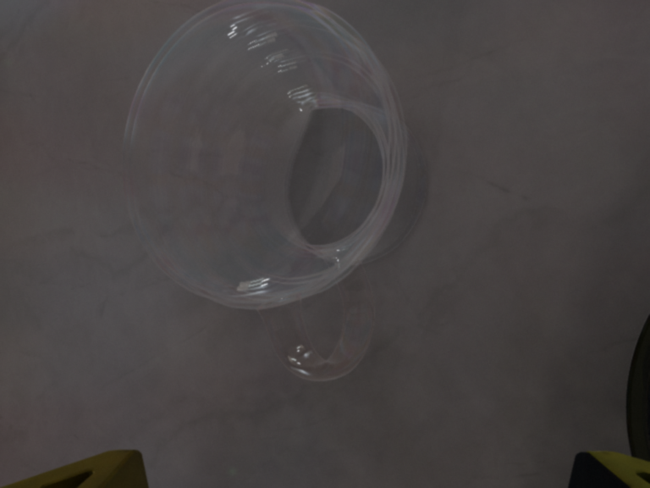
Which is further into the scene, the point at x=649, y=211 or the clear glass vessel @ x=269, y=108?
point at x=649, y=211
How far from the camera would you say the point at x=387, y=412 is (centimetres)? Digits only.
23.8
how far away is the point at x=614, y=363 from the clear glass vessel @ x=269, y=108
(Unit: centimetres) Digits only.
15.5
Tell me the distance from the viewpoint to the point at x=604, y=459. (Unit: centimetres) Digits only.
8.2
How far back from the lens is the point at x=633, y=79 (centimetres)? Digits only.
19.6
Does the point at x=135, y=296 appear closer to the camera than the point at x=614, y=363 in this picture? Reply YES or NO.
NO
How distant is the point at x=272, y=451 from the point at x=387, y=412 (centimetres)? Digits only.
7.0
How far is the point at x=272, y=451 from where the picture was taken (centimetres)? Digits only.
26.9
